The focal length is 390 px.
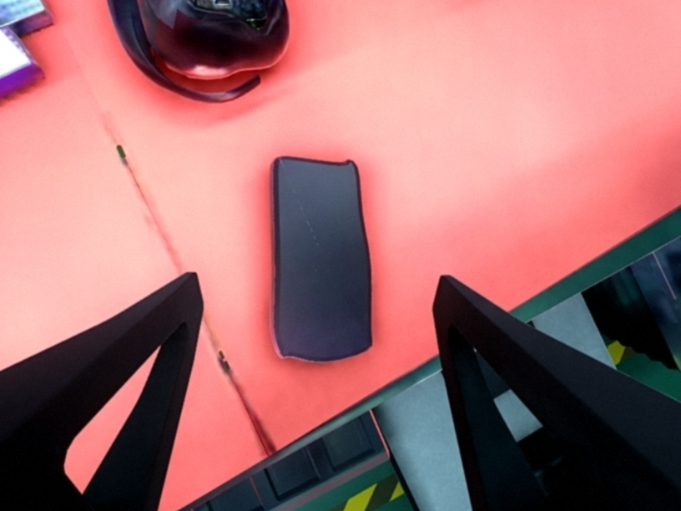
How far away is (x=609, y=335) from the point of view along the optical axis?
907mm

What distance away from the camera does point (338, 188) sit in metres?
0.164

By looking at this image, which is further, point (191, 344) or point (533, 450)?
point (533, 450)

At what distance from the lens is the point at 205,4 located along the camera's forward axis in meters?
0.143

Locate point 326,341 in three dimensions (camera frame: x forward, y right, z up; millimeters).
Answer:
(160, -6, -36)

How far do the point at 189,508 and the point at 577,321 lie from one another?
78.7 cm

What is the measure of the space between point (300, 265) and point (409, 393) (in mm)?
602

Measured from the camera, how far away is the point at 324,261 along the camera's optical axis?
0.161 m

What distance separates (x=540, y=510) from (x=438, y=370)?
122mm

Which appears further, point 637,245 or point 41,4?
point 637,245

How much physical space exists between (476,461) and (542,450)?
0.720m

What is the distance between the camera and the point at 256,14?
0.146 metres

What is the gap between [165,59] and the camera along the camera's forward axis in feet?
0.492

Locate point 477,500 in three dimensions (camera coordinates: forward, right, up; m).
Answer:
(0.091, 0.031, -0.057)

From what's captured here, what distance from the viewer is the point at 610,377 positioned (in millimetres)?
64

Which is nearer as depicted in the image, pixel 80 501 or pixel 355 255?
pixel 80 501

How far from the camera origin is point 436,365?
0.188 m
